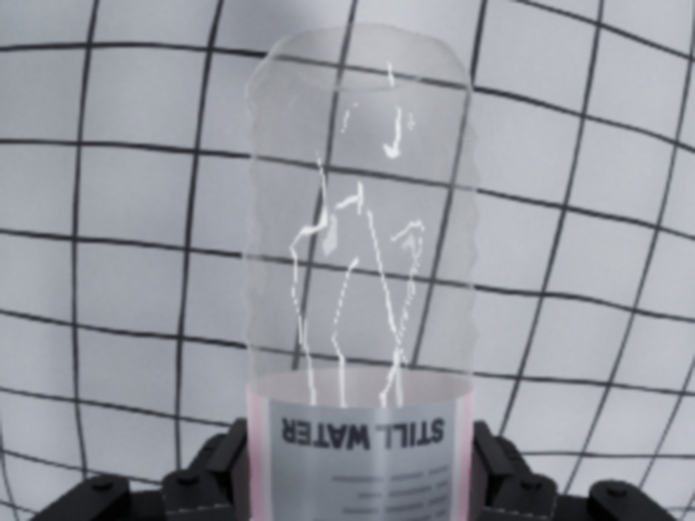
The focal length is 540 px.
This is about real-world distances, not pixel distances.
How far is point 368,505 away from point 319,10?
0.161m

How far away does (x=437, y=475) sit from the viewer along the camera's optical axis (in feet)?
0.373

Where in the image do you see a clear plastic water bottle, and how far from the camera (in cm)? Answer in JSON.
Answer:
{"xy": [385, 239], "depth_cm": 11.1}

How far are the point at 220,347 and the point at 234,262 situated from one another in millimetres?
36

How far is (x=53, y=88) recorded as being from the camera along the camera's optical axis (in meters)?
0.183

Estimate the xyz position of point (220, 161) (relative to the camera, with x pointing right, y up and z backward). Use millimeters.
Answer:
(-47, 37, -195)

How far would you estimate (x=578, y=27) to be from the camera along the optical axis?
7.36 inches

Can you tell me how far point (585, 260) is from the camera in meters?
0.212

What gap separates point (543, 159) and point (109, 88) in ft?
0.547

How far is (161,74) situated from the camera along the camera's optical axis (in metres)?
0.185

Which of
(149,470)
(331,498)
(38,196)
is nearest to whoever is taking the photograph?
(331,498)

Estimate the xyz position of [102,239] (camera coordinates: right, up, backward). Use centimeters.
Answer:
(-9.6, 1.0, -19.9)

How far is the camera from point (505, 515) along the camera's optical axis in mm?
84

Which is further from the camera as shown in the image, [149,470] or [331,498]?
[149,470]

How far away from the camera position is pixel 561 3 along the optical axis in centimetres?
18.4

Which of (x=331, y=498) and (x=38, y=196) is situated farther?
(x=38, y=196)

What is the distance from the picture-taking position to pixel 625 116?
0.197 m

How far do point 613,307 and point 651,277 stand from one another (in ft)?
0.075
